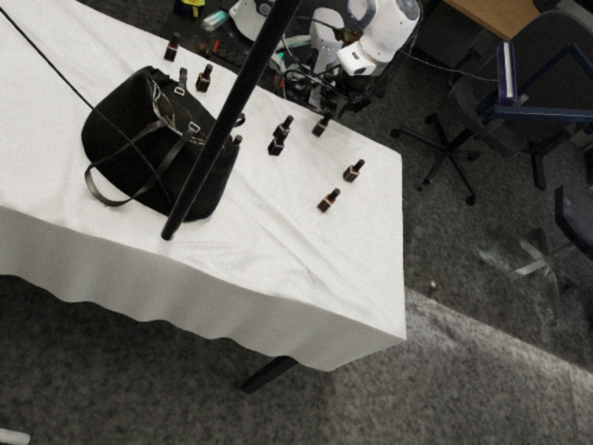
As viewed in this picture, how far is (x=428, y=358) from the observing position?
2.248 meters

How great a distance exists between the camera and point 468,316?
249.1 cm

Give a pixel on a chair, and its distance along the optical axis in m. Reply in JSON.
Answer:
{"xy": [577, 225], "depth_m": 2.428}

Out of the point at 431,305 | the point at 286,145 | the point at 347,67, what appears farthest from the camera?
the point at 431,305

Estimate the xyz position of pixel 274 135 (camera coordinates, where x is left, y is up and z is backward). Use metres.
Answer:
(0.058, 0.229, -1.333)

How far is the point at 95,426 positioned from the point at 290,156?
101.6cm

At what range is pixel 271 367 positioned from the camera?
5.222ft

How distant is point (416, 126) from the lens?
3.101 metres

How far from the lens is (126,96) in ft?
3.308

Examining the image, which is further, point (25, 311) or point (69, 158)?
point (25, 311)

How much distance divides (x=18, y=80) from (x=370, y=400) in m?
1.638

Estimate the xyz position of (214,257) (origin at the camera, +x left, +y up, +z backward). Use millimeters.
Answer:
(174, -74, -1066)

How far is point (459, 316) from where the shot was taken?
2.462 meters

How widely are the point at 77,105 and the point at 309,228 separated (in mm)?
599

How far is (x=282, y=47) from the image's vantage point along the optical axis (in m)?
1.510

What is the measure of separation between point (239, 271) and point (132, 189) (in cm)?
28.3

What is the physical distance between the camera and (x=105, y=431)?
154.0 centimetres

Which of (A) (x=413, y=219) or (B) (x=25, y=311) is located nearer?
(B) (x=25, y=311)
